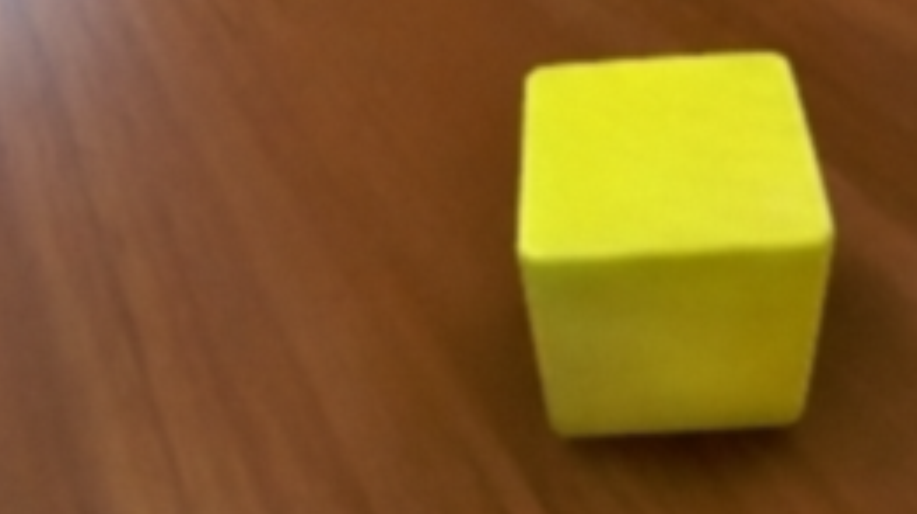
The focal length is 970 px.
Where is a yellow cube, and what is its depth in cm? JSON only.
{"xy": [652, 291], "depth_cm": 8.5}
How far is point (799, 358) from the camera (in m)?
0.090
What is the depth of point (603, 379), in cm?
9.6
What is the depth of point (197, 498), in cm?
11.0
